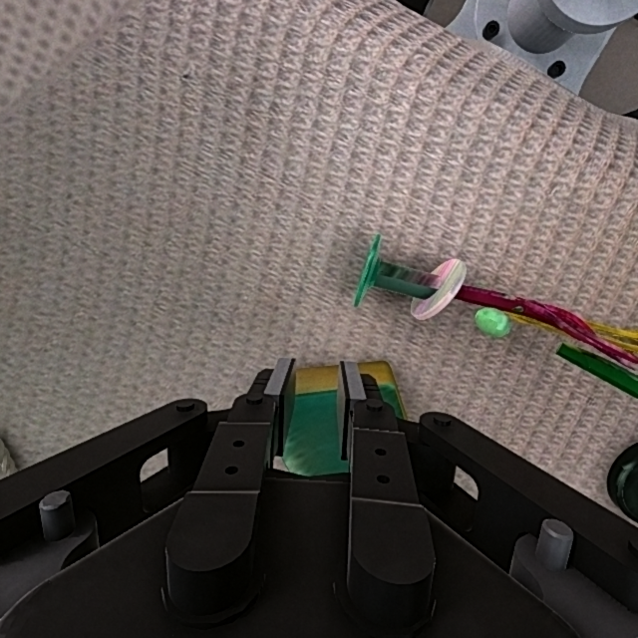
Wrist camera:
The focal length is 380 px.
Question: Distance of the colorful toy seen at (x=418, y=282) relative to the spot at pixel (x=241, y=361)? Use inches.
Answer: 4.5

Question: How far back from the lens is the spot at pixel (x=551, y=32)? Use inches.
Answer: 22.3

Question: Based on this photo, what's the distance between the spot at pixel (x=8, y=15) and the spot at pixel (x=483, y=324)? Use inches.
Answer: 10.8

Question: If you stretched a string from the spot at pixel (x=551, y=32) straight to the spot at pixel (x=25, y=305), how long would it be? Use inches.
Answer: 29.5

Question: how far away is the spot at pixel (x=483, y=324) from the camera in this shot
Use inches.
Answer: 6.7

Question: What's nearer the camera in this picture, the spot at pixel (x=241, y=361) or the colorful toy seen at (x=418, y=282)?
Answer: colorful toy seen at (x=418, y=282)

